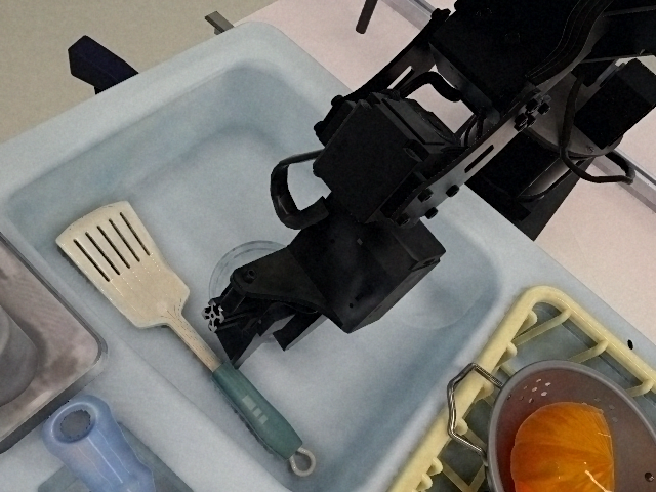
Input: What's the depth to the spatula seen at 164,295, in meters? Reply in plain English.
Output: The distance from the camera to the spatula seen at 164,295 is 0.286 m.
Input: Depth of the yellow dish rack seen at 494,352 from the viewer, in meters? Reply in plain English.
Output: The yellow dish rack seen at 494,352 appears at a camera distance of 0.252 m.
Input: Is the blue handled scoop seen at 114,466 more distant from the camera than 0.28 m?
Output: No.
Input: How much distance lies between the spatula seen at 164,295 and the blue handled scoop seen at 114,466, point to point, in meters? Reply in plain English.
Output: From the spatula seen at 164,295 to the blue handled scoop seen at 114,466 it is 0.122 m.
